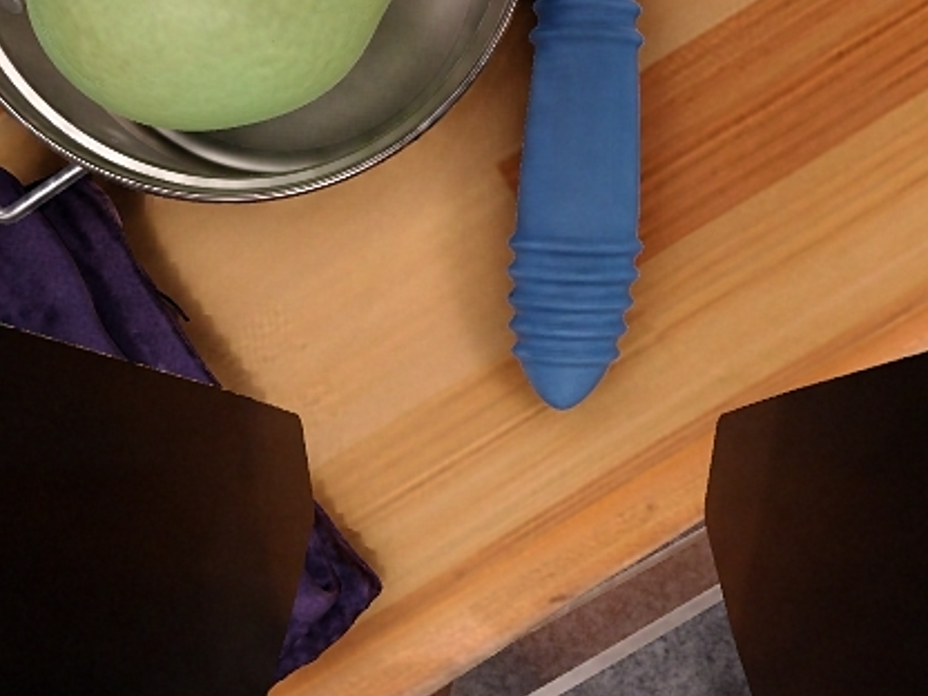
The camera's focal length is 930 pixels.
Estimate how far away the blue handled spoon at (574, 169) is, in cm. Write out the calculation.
True span ≈ 2.1 cm
Edges: (519, 165), (640, 174)
Span in the image = √((640 − 519)² + (174 − 165)²) = 121 px
Distance = focal length × true span ÷ span in the image = 930 × 2.1 ÷ 121 = 16.1 cm
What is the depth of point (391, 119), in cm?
17.6
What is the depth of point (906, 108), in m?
0.173
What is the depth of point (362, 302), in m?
0.181
